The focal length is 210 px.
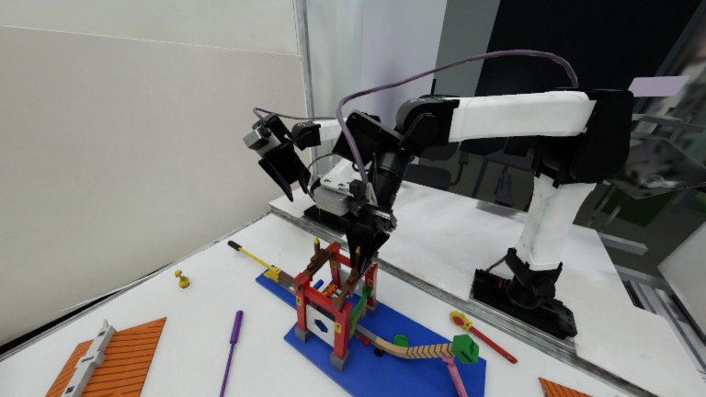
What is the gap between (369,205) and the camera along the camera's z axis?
0.922 feet

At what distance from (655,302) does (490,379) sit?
21.14 inches

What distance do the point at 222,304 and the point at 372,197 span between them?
50.7 centimetres

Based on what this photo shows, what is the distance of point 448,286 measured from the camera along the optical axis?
57.0cm

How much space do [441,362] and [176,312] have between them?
0.604 meters

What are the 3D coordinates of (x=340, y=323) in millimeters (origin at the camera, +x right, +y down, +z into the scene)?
(-21, 207, 352)

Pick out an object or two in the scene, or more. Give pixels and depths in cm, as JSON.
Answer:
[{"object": "truss", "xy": [354, 278], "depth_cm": 34.1}, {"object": "green block", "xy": [467, 354], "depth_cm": 29.1}, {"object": "pole", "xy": [276, 276], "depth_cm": 54.7}, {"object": "yellow scalloped toy", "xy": [463, 321], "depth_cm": 46.4}]

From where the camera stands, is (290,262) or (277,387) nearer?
(277,387)

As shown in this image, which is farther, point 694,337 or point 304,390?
point 694,337

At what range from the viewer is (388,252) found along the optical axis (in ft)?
2.225

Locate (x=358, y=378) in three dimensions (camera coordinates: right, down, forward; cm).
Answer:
(0.9, 33.2, 39.0)

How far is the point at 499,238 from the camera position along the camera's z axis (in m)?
0.740

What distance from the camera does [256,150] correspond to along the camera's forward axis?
19.73 inches

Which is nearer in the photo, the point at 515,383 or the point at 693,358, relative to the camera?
the point at 515,383

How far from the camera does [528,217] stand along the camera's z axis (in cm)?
41.1

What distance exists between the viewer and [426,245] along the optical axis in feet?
2.313

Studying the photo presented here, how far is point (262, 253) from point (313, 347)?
345 millimetres

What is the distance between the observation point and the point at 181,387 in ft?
1.264
